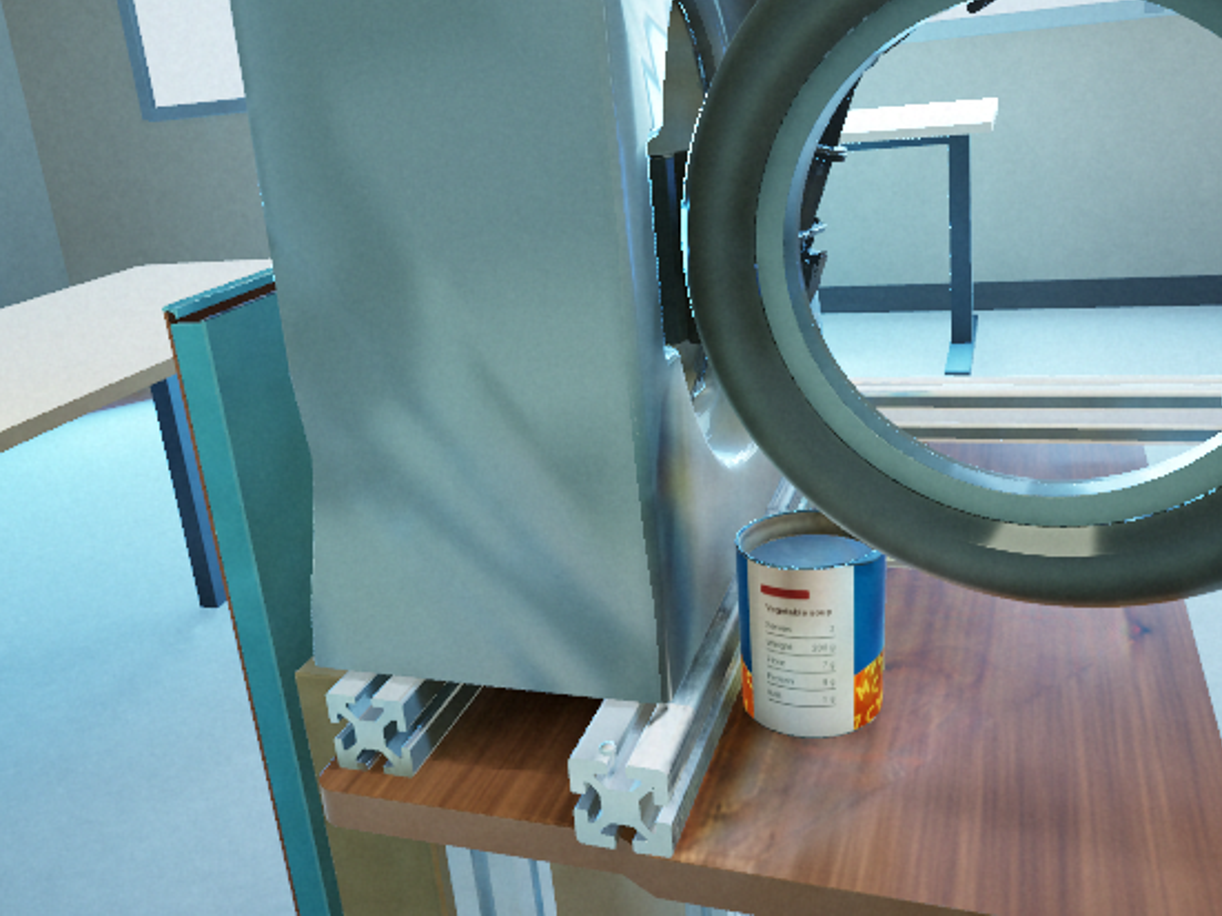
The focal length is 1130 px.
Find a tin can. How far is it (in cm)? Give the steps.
Position in the image: (817, 648)
Opposite edges: (741, 642), (884, 646)
Span in the image = sqrt((884 - 741)^2 + (646 - 642)^2) = 143 px
True span: about 6.2 cm
Distance = focal length * true span / span in the image = 1130 * 6.2 / 143 = 49.0 cm
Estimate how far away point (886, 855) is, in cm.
42.3
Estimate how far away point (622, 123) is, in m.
0.399
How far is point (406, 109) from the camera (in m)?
0.417
